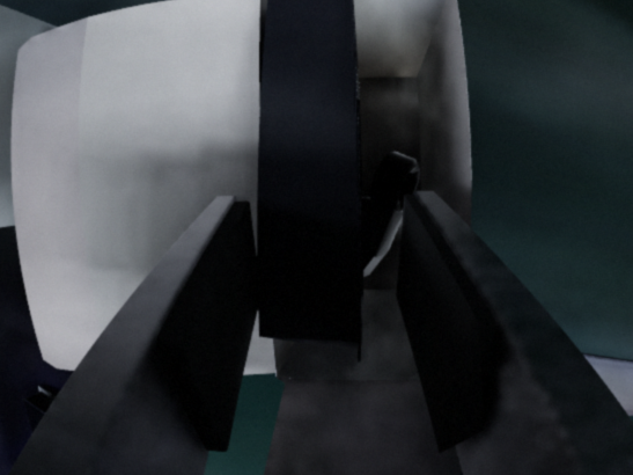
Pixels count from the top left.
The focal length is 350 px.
Prompt: From where this photo was taken, how far away is the point at (575, 169), in m?
Response: 0.148 m

Prompt: How far does the point at (243, 45) lie from the point of view of this shot, in m?
Response: 0.074 m

Prompt: Does the point at (117, 423) sit beyond the 0.042 m mark from the camera? Return a boolean.
Response: False

Prompt: Identify whichever of the point at (615, 177) and the point at (164, 129) lies farther from the camera.
Response: The point at (615, 177)

Prompt: closer to camera: the point at (464, 173) or the point at (611, 19)?
Response: The point at (464, 173)

Prompt: Can you estimate how far the point at (611, 19) is from the point at (164, 129), in m?
Response: 0.240 m

Prompt: Measure how far the point at (464, 173) and the point at (117, 423) are from each other. I need it in m.
Response: 0.082 m

